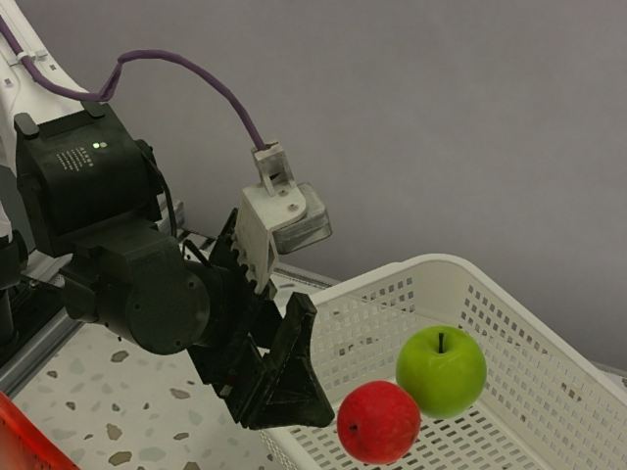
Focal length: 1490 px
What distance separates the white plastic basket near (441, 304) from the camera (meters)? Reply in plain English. It's roughly 1.35 m from the lens.
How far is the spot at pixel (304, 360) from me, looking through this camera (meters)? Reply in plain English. I'd say 1.03 m.
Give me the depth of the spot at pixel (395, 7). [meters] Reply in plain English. Its depth is about 1.33 m.
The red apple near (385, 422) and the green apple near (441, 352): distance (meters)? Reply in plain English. About 0.10 m.
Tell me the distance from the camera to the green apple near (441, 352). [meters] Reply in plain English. Looks like 1.29 m.
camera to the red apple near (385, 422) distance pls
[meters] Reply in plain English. It's 1.23 m away.
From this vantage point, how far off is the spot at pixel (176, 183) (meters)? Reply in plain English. Roughly 1.59 m.
